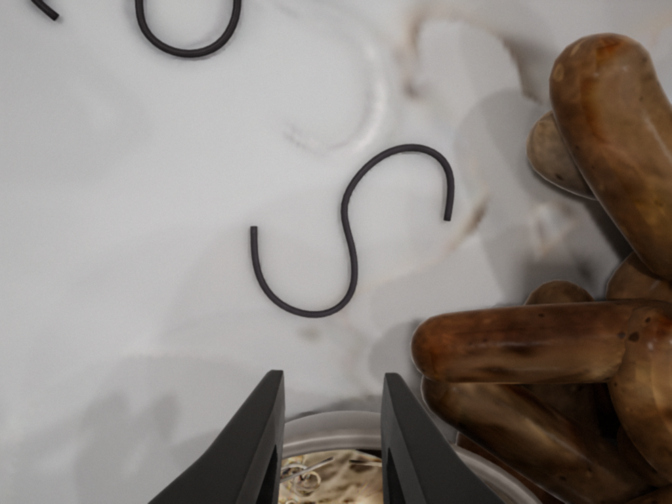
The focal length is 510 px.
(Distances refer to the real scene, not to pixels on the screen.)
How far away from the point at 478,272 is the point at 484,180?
0.04m

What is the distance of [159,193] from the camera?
0.748 feet

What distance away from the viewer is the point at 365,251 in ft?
0.78

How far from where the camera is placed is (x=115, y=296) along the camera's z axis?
0.24 metres

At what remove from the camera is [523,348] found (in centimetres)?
20.1

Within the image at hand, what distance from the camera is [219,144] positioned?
8.77 inches

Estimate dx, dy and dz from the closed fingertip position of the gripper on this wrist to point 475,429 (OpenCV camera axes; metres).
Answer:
(0.061, 0.046, 0.109)

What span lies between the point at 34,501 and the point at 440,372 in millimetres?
228

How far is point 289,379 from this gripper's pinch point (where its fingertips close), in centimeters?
15.0

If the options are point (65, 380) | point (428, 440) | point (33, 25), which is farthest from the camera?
point (65, 380)

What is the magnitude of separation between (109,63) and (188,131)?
4.2 cm

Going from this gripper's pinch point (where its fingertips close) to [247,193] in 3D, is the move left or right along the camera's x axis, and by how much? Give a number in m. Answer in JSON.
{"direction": "left", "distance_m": 0.039}

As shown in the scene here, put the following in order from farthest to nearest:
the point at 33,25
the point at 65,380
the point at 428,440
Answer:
1. the point at 65,380
2. the point at 33,25
3. the point at 428,440

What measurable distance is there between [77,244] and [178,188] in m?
0.06

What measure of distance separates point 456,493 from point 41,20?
234 millimetres

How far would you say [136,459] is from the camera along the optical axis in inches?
10.42

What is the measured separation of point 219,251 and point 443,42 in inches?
5.32

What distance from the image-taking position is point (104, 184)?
0.743ft

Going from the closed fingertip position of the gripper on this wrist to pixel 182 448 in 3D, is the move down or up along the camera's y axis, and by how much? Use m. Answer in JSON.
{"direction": "down", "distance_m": 0.072}

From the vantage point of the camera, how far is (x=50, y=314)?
242 millimetres

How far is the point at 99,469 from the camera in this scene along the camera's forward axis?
0.27 meters

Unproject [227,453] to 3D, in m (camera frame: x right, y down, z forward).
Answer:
(-0.016, 0.030, 0.074)

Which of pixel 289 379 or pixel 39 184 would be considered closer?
pixel 39 184

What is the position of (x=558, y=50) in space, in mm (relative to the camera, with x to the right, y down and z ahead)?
(95, -86, 216)

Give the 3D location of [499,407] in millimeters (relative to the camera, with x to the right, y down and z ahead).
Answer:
(70, 66, 216)

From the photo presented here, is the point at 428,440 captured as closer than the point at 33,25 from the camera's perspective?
Yes

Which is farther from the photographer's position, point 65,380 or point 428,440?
point 65,380
